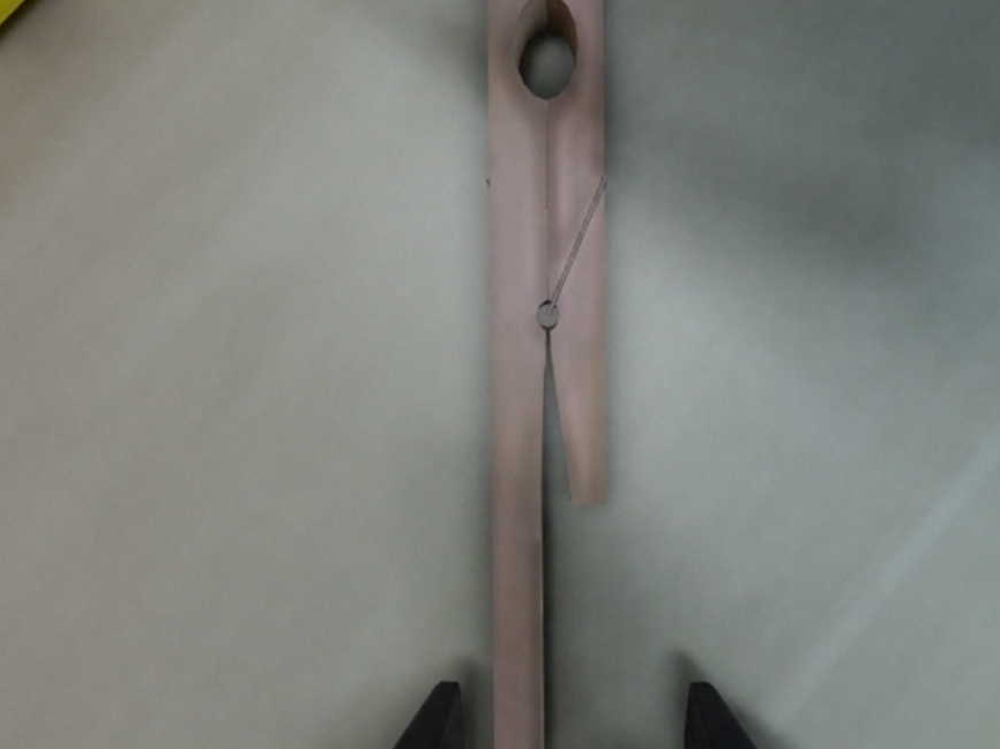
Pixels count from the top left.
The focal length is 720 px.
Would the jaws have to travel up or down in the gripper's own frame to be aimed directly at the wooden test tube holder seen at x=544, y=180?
Up.
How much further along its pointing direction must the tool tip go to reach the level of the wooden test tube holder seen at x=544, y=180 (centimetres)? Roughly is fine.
4 cm.
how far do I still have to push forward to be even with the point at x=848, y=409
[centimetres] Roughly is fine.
3 cm.
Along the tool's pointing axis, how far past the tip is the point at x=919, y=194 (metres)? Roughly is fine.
0.05 m.
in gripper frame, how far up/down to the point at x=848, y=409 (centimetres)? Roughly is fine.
3 cm up.
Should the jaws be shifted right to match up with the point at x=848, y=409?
Yes.
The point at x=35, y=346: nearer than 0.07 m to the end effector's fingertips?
No.
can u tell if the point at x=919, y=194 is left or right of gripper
Right.
